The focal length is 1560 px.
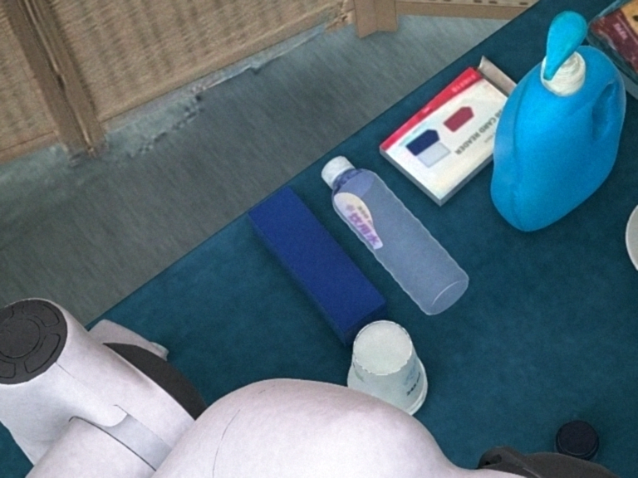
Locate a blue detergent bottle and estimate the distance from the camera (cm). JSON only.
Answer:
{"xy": [530, 184], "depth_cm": 145.2}

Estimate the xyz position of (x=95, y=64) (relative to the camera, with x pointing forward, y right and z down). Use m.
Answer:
(2.305, -0.331, -0.258)

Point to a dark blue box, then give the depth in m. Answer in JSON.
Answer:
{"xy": [326, 270], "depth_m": 1.507}

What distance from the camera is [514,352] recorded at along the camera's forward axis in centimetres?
149.6

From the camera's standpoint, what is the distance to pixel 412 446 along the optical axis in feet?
2.66

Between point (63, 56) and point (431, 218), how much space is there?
0.87 metres

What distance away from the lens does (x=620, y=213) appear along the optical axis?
155.0cm

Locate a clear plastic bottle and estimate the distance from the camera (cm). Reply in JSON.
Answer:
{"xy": [374, 201], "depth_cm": 151.7}

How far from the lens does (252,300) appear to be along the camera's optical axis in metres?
1.54

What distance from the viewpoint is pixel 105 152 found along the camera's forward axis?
2504 millimetres

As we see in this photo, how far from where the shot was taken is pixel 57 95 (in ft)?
7.62

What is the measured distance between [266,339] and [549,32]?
0.42 m

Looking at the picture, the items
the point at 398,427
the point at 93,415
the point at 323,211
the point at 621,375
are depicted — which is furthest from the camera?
the point at 323,211

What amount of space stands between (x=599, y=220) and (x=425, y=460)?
77.9cm

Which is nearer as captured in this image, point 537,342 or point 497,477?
point 497,477

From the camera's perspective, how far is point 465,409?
1.48 m

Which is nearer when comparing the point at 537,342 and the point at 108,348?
the point at 108,348

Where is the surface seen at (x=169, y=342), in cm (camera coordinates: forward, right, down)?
(153.1, -14.7, 10.1)

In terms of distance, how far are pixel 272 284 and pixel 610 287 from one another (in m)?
0.33

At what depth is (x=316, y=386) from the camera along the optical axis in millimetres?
868
